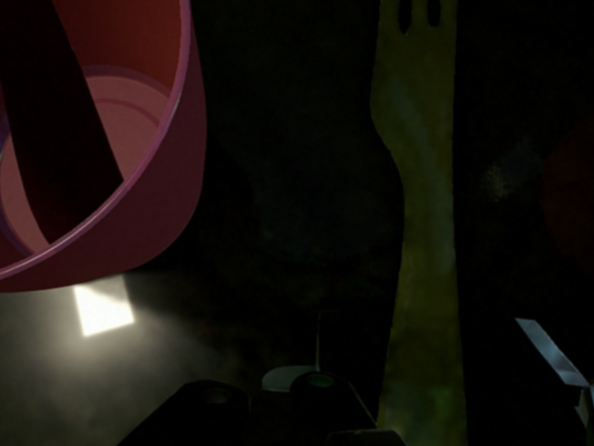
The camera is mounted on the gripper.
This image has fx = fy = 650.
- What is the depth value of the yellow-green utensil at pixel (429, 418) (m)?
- Looks like 0.162m.
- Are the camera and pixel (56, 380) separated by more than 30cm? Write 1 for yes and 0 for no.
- 0
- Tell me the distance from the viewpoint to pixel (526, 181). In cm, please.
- 17.7cm, roughly.
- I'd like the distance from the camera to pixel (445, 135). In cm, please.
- 17.4cm from the camera.
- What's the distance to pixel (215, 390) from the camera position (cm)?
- I'd estimate 11.5cm.
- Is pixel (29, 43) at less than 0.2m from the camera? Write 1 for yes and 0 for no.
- 1
